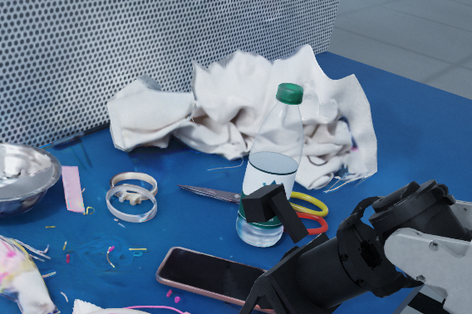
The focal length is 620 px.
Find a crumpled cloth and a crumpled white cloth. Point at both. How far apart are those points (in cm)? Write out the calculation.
Crumpled cloth: at (230, 74), depth: about 104.7 cm
Crumpled white cloth: at (153, 120), depth: about 109.5 cm
Gap across the image: about 15.2 cm
Depth gap = 109.5 - 104.7 = 4.8 cm
Total distance = sqrt(gap across the image^2 + depth gap^2) = sqrt(15.2^2 + 4.8^2) = 15.9 cm
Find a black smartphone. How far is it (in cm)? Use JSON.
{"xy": [222, 276], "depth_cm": 79.5}
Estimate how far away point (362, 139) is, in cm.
108.7
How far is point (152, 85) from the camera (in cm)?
115.2
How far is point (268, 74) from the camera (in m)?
1.038
